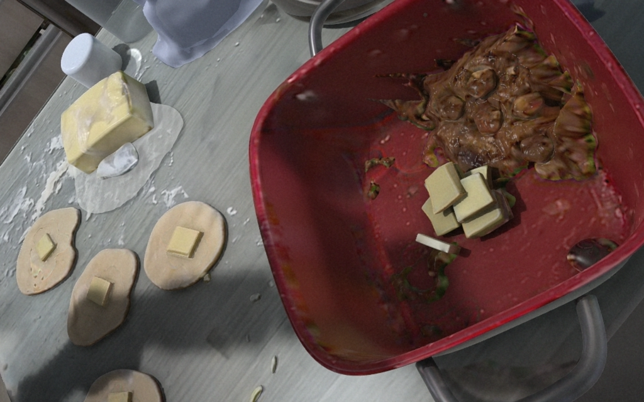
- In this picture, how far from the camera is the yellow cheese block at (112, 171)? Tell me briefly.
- Looks like 71.3 cm.
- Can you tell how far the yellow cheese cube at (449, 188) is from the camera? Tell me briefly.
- The camera is 45.0 cm from the yellow cheese cube at (449, 188).
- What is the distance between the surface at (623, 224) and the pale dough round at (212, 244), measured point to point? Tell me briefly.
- approx 35.9 cm
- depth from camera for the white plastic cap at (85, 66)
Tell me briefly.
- Roughly 76.6 cm.
